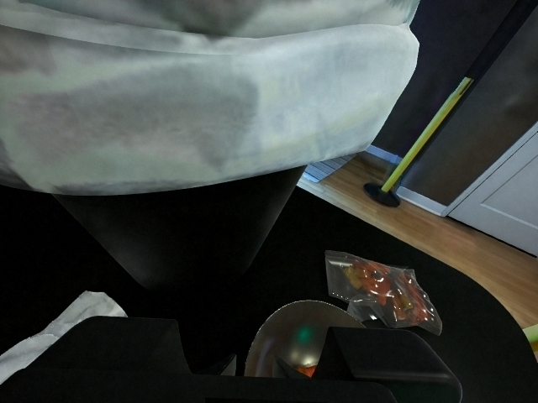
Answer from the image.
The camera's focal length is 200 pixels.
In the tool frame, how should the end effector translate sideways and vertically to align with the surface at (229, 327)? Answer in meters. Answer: Left 0.031 m, down 0.046 m
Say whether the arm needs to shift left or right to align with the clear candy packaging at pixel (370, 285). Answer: Right
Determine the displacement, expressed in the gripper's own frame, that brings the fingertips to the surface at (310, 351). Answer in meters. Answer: Right 0.050 m, down 0.059 m, forward 0.057 m
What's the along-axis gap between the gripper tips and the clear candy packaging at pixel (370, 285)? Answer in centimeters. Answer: 12.2 cm
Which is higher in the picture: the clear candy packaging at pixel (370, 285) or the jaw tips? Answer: The clear candy packaging at pixel (370, 285)
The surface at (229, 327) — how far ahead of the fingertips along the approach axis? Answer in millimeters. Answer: 72 mm
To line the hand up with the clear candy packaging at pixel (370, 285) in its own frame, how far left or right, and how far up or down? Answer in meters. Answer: Right 0.138 m, down 0.031 m
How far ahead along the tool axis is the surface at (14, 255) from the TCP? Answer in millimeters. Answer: 99 mm
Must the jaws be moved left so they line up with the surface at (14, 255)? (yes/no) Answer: Yes
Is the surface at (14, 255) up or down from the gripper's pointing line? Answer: Up
